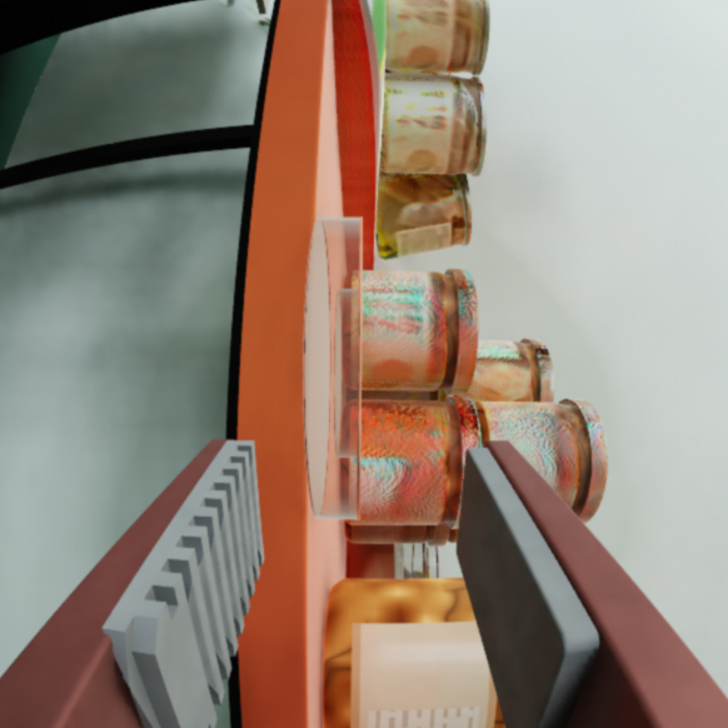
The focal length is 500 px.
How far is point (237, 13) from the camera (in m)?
0.794
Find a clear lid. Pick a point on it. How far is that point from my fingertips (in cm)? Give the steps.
Where the fingertips would meet: at (359, 502), depth ≈ 7.3 cm
Clear lid: at (343, 272), depth ≈ 10.4 cm
Forward = object depth - fingertip depth = 10.4 - 7.3 = 3.1 cm
Right of the fingertips ≈ -0.3 cm
Down from the fingertips ≈ -4.4 cm
Distance = sqrt(forward^2 + right^2 + down^2) = sqrt(3.1^2 + (-0.3)^2 + (-4.4)^2) = 5.4 cm
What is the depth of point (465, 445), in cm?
28.1
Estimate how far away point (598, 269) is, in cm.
71.1
